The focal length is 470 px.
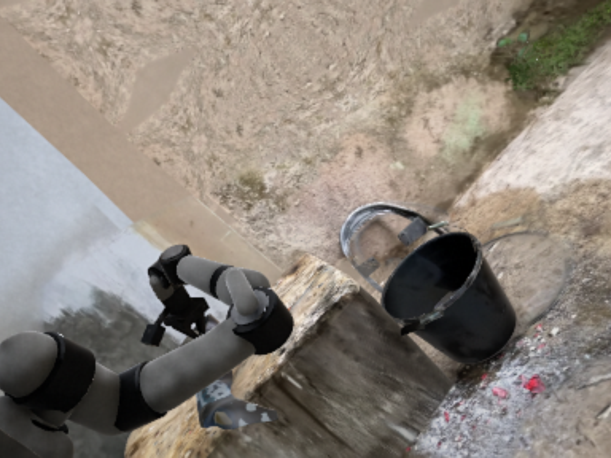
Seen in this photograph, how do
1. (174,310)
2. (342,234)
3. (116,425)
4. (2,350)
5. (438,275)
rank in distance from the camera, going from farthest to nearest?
1. (342,234)
2. (438,275)
3. (174,310)
4. (116,425)
5. (2,350)

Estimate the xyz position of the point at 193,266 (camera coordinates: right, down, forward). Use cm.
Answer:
(-20.4, 6.9, 85.1)

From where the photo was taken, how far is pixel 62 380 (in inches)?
22.98

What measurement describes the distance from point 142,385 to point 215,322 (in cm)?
43.2

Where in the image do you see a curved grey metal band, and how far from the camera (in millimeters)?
(360, 213), 1673 millimeters

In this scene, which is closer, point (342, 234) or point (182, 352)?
point (182, 352)

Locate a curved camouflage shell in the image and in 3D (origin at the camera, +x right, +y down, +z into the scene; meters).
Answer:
(218, 395), at (-0.187, 0.359, 1.010)

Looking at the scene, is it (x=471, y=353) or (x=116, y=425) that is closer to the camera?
(x=116, y=425)

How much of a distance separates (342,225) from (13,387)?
3.997 ft

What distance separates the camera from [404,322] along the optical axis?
109.9cm

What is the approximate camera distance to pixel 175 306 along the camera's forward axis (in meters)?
0.994

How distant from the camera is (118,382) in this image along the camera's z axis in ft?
2.262

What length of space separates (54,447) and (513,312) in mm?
1009

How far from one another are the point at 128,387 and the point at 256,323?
0.694 feet

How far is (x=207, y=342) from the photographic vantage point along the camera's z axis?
27.09 inches

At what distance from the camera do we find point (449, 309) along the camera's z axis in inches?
41.48

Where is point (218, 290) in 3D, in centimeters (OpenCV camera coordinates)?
(-14.4, 10.3, 78.1)

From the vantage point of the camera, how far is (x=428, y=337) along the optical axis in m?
1.138

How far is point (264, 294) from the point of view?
27.73 inches

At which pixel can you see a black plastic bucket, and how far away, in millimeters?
(447,294), 1320 millimeters
